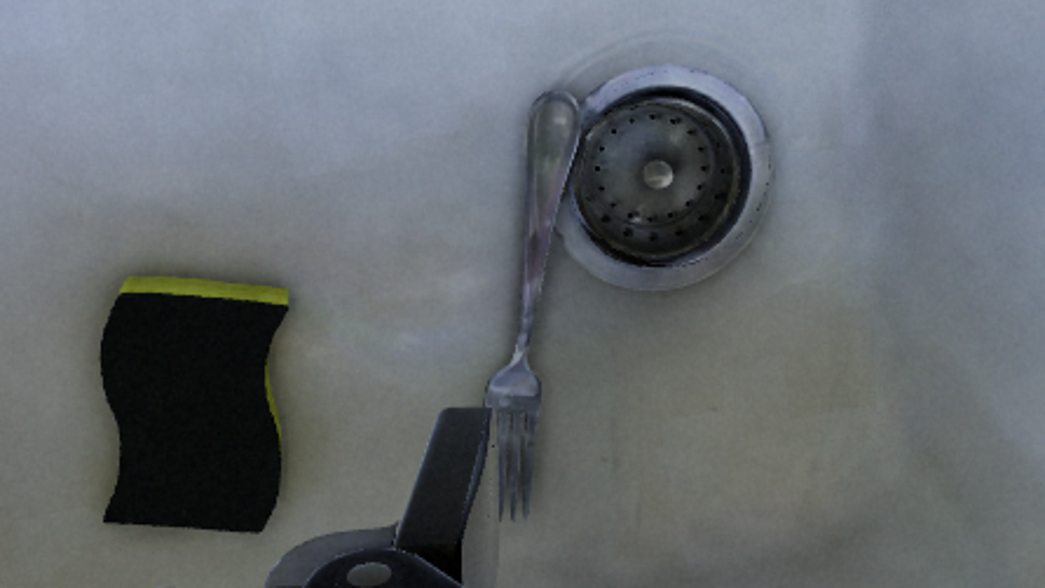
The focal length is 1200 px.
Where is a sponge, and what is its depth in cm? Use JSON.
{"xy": [174, 329], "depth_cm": 52.0}
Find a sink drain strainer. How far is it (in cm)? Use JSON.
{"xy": [657, 162], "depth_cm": 58.1}
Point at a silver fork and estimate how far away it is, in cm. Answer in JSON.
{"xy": [507, 387], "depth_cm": 58.9}
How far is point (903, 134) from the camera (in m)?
0.57
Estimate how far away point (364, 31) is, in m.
0.52
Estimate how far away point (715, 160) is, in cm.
59.8
